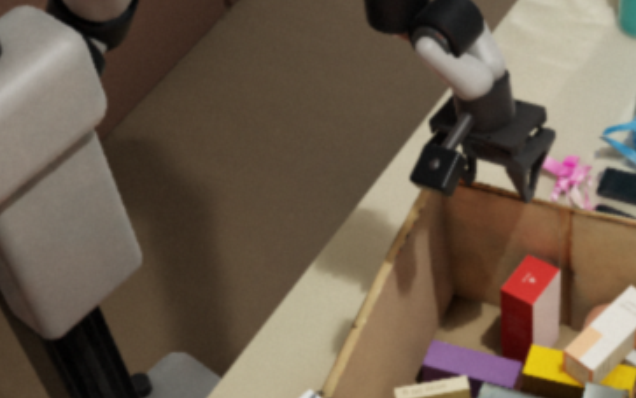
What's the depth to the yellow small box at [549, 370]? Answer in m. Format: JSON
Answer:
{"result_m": 1.39}
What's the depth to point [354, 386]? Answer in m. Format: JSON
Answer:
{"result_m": 1.30}
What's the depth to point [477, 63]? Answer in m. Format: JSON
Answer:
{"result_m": 1.21}
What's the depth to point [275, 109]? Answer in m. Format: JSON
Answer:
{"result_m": 2.97}
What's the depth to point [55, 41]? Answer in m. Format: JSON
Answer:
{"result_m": 1.33}
